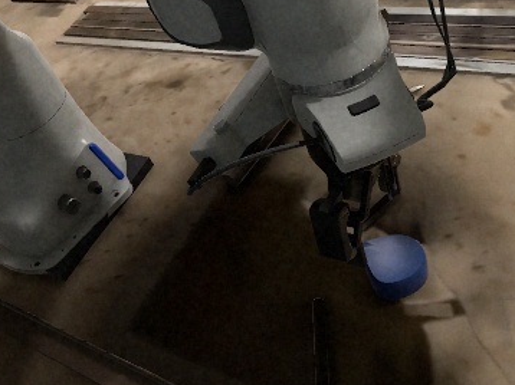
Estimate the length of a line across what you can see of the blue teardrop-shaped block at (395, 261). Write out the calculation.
Real span ≈ 6.5 cm
Edges: (390, 235), (402, 298)
Span in the image = √((402 − 390)² + (298 − 235)²) = 64 px
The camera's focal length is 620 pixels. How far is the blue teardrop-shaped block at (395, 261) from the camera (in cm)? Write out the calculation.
Depth = focal length × real span ÷ span in the image = 620 × 6.5 ÷ 64 = 63.0 cm
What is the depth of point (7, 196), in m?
0.763
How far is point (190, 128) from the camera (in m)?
0.902
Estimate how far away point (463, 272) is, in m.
0.610
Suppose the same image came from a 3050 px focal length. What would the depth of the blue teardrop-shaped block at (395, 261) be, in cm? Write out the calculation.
Depth = focal length × real span ÷ span in the image = 3050 × 6.5 ÷ 64 = 309.8 cm
